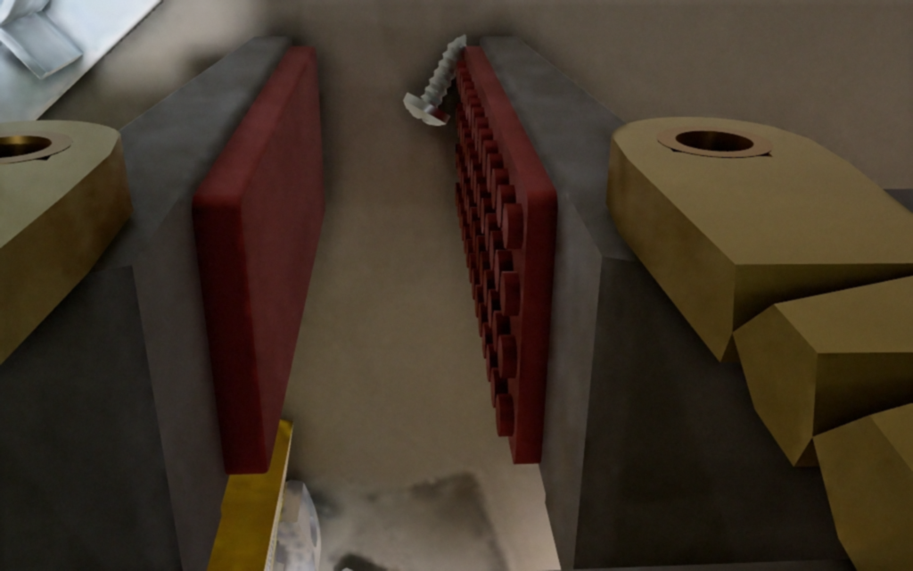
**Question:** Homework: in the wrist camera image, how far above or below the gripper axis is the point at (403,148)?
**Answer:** Down 0.1 in

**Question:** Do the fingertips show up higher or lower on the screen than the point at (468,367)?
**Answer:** Higher

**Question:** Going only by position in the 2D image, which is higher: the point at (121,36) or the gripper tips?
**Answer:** The point at (121,36)

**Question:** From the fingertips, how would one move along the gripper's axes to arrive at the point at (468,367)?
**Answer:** Right 0.4 in, down 1.4 in and forward 0.2 in

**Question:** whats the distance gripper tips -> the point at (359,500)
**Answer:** Approx. 2.4 in

